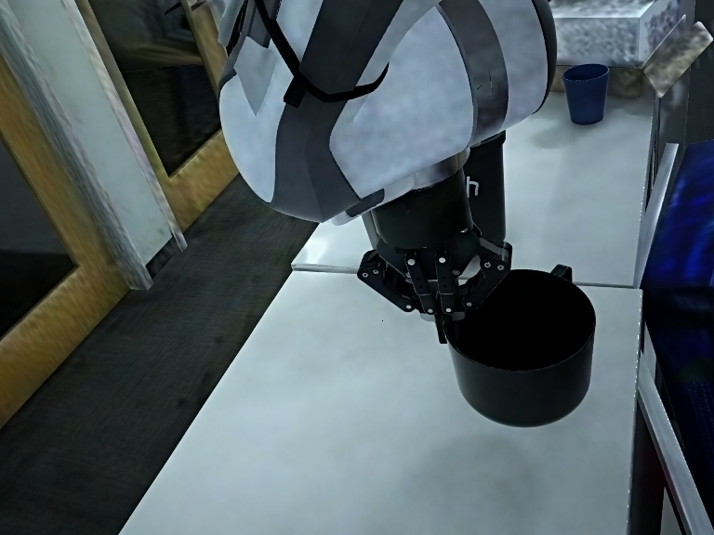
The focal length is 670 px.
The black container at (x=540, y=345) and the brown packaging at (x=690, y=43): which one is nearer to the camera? the black container
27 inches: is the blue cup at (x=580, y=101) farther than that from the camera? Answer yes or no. yes
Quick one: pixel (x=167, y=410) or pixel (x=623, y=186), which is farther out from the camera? pixel (x=167, y=410)
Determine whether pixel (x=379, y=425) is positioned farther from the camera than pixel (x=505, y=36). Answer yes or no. yes
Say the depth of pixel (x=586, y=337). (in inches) 23.2 inches
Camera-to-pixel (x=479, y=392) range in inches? 22.2 inches
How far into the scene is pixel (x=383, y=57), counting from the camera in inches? 9.2 inches
